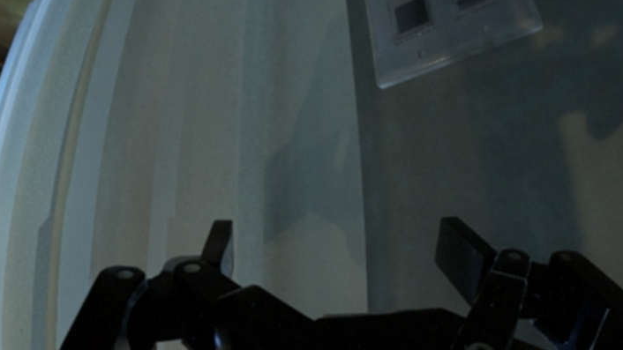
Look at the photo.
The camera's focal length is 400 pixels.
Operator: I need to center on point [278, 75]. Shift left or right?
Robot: Left, I think.
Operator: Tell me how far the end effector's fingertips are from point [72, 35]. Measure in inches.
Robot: The fingertips are 11.0in from point [72, 35].
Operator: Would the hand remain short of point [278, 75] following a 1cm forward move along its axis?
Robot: Yes.
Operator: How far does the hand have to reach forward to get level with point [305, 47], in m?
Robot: Around 0.016m to go.
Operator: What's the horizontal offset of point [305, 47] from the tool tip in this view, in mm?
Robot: Best guess: 12mm left.
